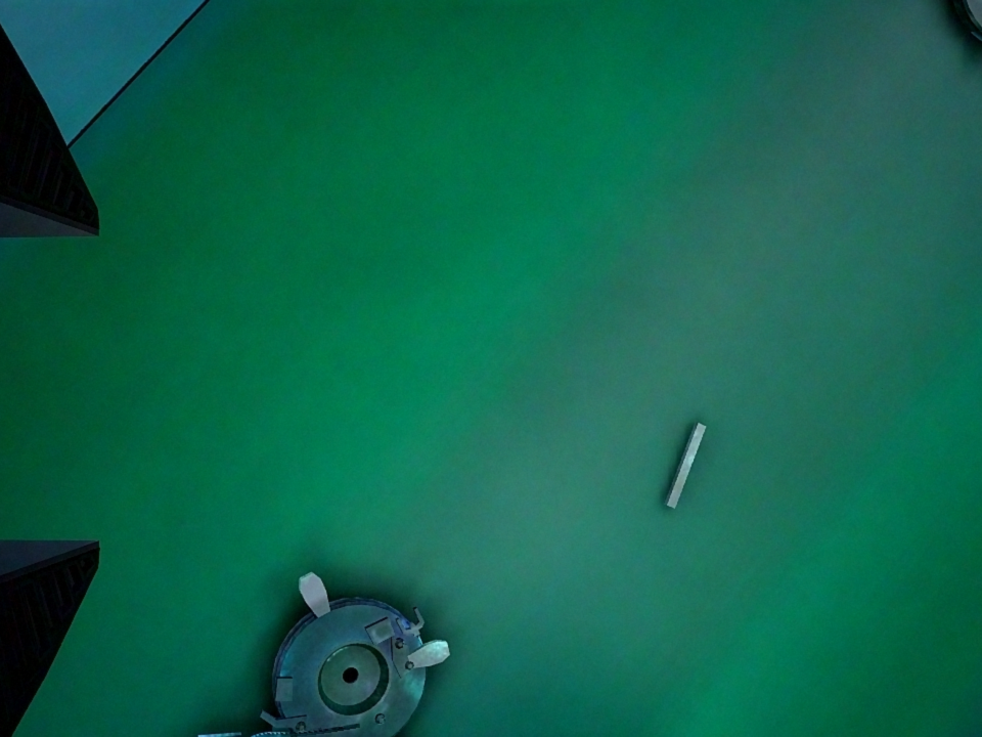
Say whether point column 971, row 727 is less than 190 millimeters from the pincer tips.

No

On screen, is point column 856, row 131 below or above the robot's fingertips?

Above

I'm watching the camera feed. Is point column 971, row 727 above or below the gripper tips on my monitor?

Below

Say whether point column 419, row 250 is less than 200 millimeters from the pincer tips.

Yes

